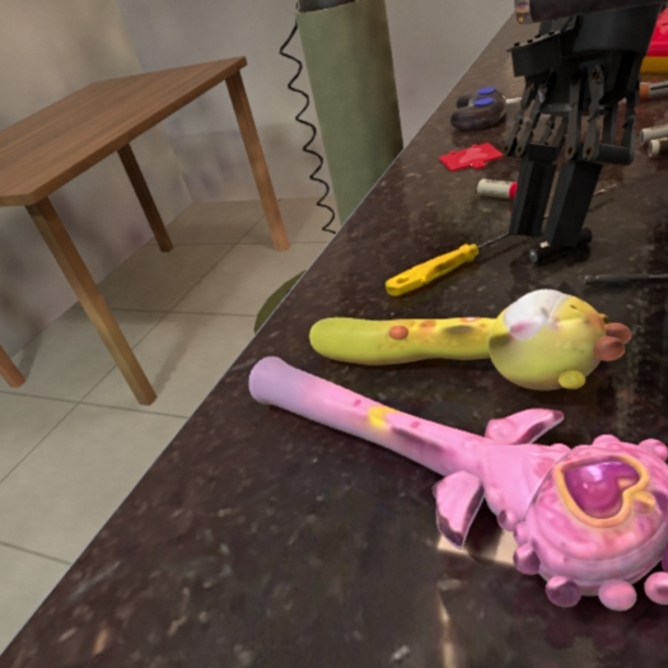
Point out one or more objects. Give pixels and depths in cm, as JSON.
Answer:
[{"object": "yellow giraffe toy", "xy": [540, 330], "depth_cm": 33.4}, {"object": "pink heart wand toy", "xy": [587, 514], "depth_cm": 24.1}]

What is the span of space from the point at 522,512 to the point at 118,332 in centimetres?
174.5

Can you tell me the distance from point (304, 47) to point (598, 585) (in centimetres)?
111.3

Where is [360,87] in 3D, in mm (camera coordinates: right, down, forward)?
(48, -411, 1151)

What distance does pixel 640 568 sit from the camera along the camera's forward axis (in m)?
0.230

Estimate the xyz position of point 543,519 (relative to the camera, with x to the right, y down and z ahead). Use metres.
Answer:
(0.093, 0.084, 0.248)

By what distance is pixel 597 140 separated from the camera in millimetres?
417

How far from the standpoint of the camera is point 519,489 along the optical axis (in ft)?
0.877

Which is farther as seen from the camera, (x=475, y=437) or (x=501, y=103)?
(x=501, y=103)

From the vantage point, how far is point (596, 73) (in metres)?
0.425

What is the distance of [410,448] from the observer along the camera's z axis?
12.49 inches

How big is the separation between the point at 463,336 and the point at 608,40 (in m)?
0.206

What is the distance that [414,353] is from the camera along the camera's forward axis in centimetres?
40.1

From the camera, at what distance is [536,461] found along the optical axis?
276 millimetres

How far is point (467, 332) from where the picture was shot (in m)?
0.381

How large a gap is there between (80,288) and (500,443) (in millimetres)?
1647
